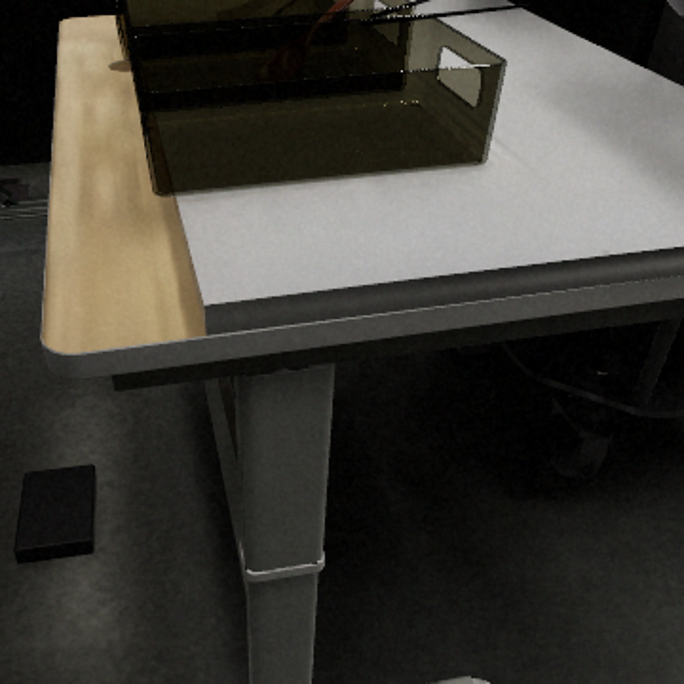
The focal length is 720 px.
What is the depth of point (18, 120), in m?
1.991
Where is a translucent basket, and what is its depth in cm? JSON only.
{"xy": [386, 113], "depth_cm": 51.2}
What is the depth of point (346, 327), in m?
0.438
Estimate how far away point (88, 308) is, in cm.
44.9
